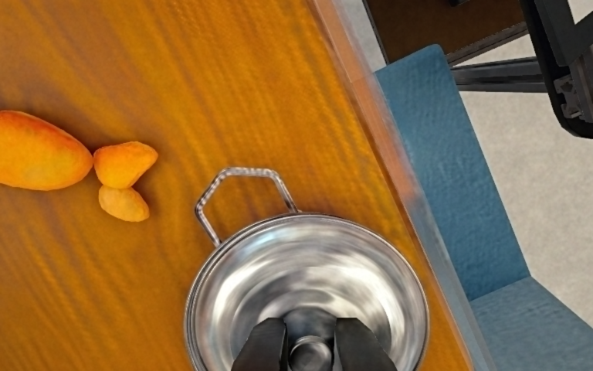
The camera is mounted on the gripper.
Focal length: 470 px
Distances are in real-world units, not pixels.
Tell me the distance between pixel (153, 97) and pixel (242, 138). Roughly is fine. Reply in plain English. 4 centimetres
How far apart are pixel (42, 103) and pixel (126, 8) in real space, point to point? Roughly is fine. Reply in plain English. Roughly 6 centimetres.
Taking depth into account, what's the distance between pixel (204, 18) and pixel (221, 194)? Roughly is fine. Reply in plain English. My estimate is 8 centimetres.
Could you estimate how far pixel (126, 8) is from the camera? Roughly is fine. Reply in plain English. Estimated at 20 centimetres.
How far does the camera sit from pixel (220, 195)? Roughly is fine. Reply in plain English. That's 22 centimetres.
